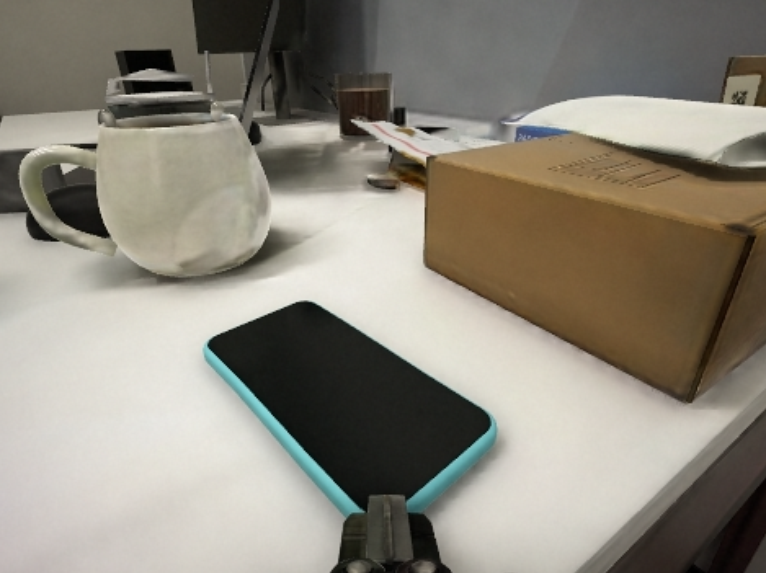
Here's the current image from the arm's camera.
Prompt: Is the smartphone at pixel <334, 371> positioned less than 44 millimetres from the arm's fingertips? Write 1 for yes and 0 for no.
Response: 0

Prompt: At what distance from the camera does the cream mug at pixel <214, 213> appear? [mm] Say it as you would aloud.
Response: two hundred ninety-two millimetres

Prompt: Give the along-axis distance from the fingertip plane to the point at <35, 373>. [mm] Say it as you would aloud.
Response: eighty-six millimetres

Prompt: Should the jaws be shifted right to match up with the point at <123, 477>? Write 1 for yes and 0 for no.
Response: 0

